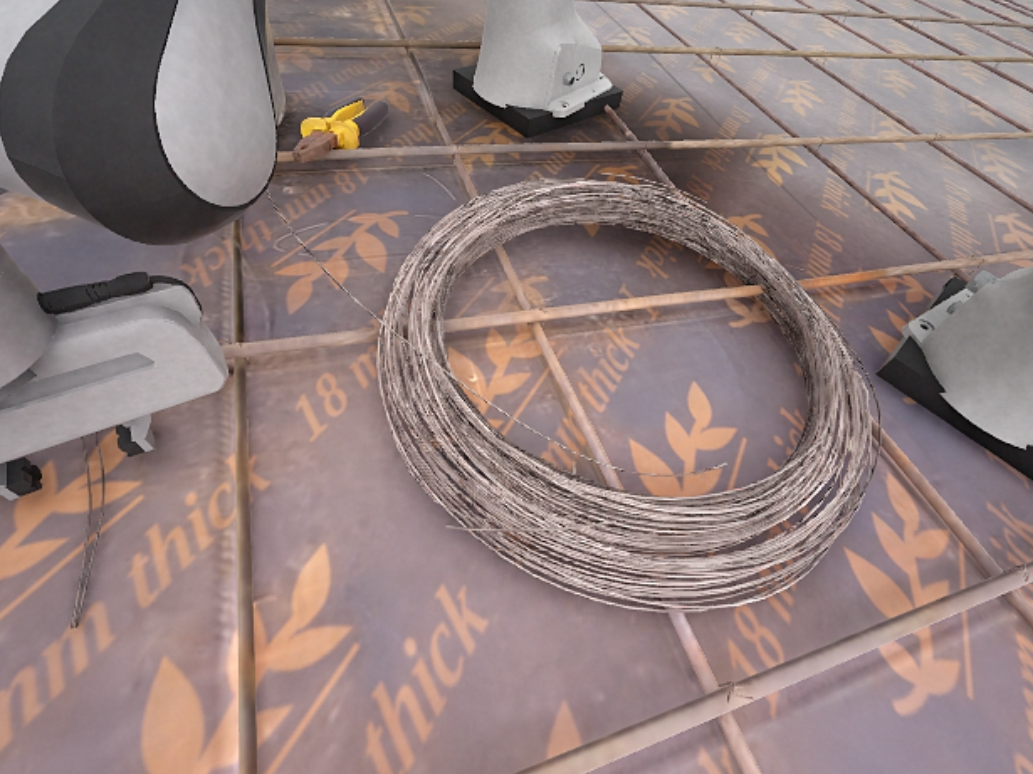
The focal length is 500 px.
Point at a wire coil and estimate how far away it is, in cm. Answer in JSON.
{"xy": [538, 492], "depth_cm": 33.0}
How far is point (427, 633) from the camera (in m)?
0.306
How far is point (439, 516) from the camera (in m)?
0.353
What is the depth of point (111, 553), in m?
0.308
